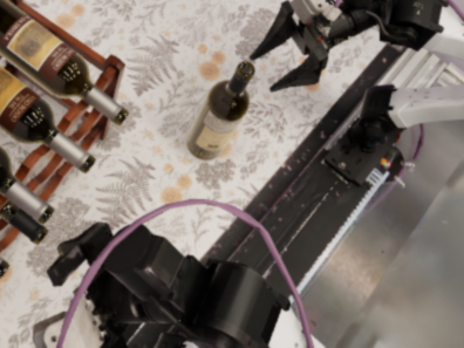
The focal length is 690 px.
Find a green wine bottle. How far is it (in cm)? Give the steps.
Location: (215, 128)
Opposite edges: (203, 100), (242, 119)
Size in the image = √((242 − 203)² + (119 − 100)²) = 43 px
True size ≈ 7.4 cm
Depth = focal length × true size ÷ size in the image = 690 × 7.4 ÷ 43 = 118.7 cm
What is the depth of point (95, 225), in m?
0.823
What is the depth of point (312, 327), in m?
1.218
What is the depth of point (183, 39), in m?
1.464
